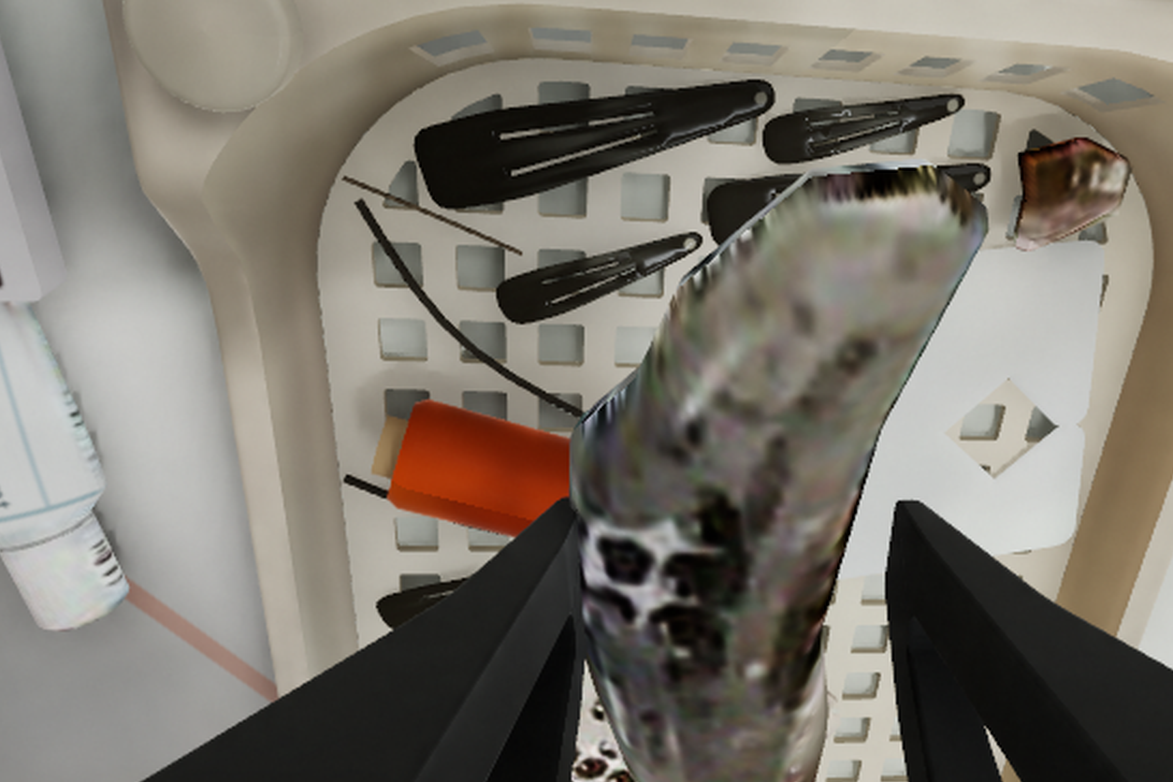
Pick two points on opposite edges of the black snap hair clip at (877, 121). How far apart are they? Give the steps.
Real span ≈ 3.5 cm
Edges: (762, 144), (964, 104)
Span in pixels = √((964 − 762)² + (144 − 104)²) = 206 px
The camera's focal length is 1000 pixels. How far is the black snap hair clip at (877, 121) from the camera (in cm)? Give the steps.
Distance from the camera = focal length × real span / span in pixels = 1000 × 3.5 / 206 = 17.0 cm
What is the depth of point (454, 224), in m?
0.169
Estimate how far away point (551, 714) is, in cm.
10.8
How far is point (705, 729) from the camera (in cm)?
12.6
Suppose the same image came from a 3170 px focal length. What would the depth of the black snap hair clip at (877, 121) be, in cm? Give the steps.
Distance from the camera = focal length × real span / span in pixels = 3170 × 3.5 / 206 = 53.9 cm
